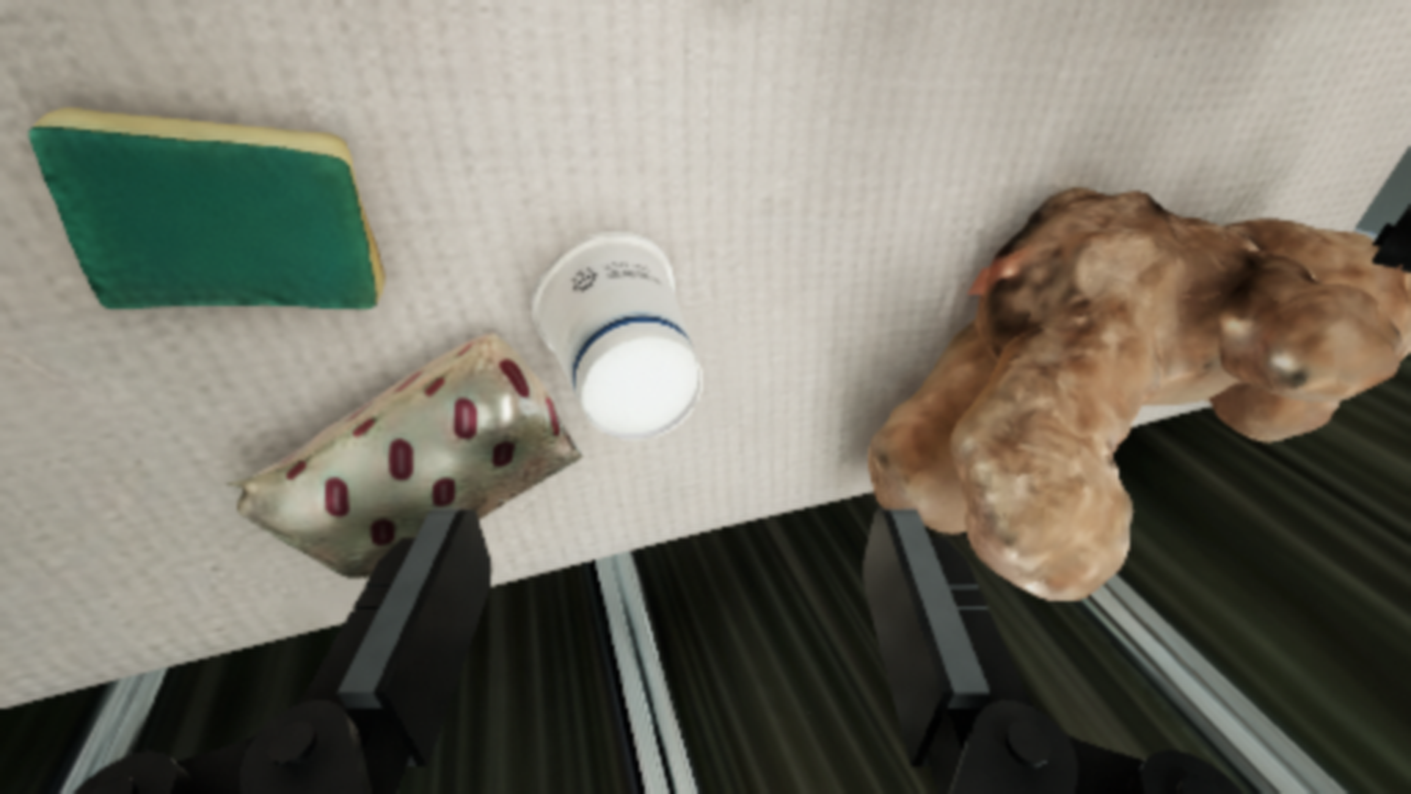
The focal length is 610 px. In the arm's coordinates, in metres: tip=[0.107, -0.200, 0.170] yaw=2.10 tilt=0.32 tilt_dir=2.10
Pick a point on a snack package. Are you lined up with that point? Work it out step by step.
Snack package: pixel (500, 425)
Spot straight below the gripper: (551, 201)
Gap right in the image: about -0.043 m
Gap up in the image: about -0.089 m
Image right, in the arm's axes = (cos(yaw), sin(yaw)) = (cos(2.10), sin(2.10)) = (-0.505, 0.863)
Image up, in the arm's axes = (-sin(yaw), cos(yaw)) = (-0.863, -0.505)
Move = gap right * image right + gap up * image up = -0.043 * (-0.505, 0.863) + (-0.089) * (-0.863, -0.505) = (0.099, 0.008) m
Target = tip + move = (0.107, -0.200) + (0.099, 0.008) = (0.206, -0.192) m
Length of the move = sqrt(0.099^2 + 0.008^2) = 0.099 m
Lined up (within 0.02 m)? 0.099 >= 0.02, so no
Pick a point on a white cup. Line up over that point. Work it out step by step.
White cup: pixel (621, 310)
Spot straight below the gripper: (551, 201)
Gap right in the image: about 0.018 m
Gap up in the image: about -0.027 m
Image right, in the arm's axes = (cos(yaw), sin(yaw)) = (cos(2.10), sin(2.10)) = (-0.505, 0.863)
Image up, in the arm's axes = (-sin(yaw), cos(yaw)) = (-0.863, -0.505)
Move = gap right * image right + gap up * image up = 0.018 * (-0.505, 0.863) + (-0.027) * (-0.863, -0.505) = (0.014, 0.029) m
Target = tip + move = (0.107, -0.200) + (0.014, 0.029) = (0.121, -0.171) m
Length of the move = sqrt(0.014^2 + 0.029^2) = 0.032 m
Lined up to begin with (within 0.02 m)? 0.032 >= 0.02, so no
